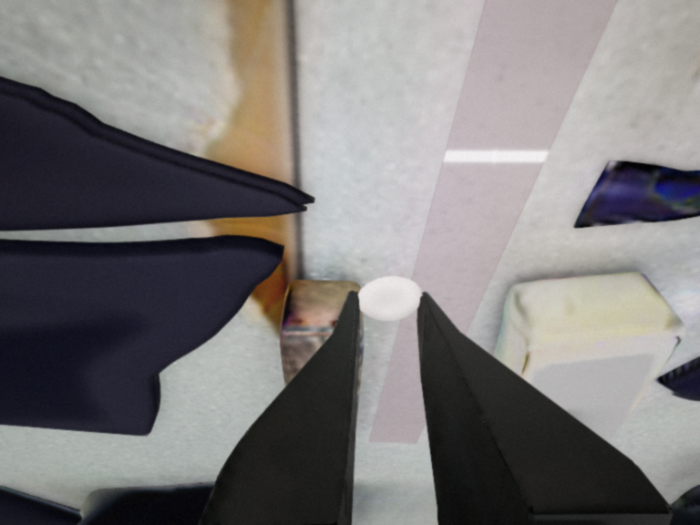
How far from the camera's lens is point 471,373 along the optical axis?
8.6cm

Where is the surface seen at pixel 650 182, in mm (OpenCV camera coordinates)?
(155, -41, 205)

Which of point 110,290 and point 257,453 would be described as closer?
point 257,453

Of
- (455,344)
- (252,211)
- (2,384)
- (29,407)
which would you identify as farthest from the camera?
(29,407)

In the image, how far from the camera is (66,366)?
293mm

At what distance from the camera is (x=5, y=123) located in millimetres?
173

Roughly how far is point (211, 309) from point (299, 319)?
6.5 centimetres

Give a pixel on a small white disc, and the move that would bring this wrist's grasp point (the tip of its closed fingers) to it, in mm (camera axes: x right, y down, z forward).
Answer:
(405, 296), offset (4, -12, -10)

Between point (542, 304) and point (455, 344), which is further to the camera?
point (542, 304)

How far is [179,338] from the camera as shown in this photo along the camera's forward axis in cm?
27.1

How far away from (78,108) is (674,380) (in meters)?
0.444

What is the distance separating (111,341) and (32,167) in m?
0.132

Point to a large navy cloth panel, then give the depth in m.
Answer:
(56, 320), 0.258 m

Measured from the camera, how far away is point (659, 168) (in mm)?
201

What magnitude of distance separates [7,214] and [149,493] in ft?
1.419

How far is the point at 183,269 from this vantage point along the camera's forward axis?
0.228m

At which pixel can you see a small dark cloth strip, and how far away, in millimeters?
(610, 197), 212 millimeters

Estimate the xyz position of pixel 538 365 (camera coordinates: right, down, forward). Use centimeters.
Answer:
(11.2, 6.1, 23.7)

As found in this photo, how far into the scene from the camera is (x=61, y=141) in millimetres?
179

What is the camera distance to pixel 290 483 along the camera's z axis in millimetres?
61
